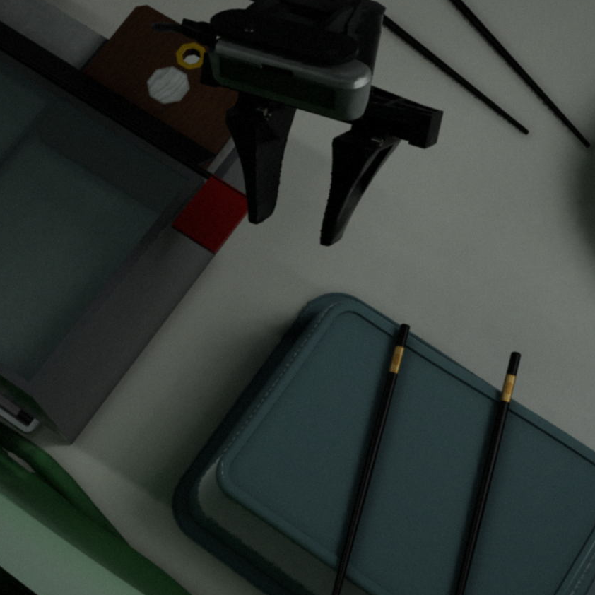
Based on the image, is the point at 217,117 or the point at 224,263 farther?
the point at 224,263

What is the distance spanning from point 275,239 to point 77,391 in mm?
217

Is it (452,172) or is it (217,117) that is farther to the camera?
(452,172)

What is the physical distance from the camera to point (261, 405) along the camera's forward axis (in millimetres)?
762

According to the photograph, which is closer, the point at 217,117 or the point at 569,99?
the point at 217,117

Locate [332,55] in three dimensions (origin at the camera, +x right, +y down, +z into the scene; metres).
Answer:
(0.017, -0.118, 0.534)

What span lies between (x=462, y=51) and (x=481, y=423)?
369 millimetres

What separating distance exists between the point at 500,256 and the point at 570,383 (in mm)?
118

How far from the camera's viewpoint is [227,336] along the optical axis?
0.876 m

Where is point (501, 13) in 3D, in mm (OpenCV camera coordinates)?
(182, -254, 982)

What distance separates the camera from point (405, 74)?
95.9cm

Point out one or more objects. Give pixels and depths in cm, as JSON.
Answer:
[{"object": "chopstick", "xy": [337, 584], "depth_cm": 71.5}]

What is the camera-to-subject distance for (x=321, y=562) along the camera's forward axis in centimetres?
73.0

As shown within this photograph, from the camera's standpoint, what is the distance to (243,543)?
791 mm

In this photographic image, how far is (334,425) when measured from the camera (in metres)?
0.759

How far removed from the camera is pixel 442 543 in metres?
0.731

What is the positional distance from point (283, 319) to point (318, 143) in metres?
0.161

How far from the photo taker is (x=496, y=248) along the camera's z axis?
0.904 meters
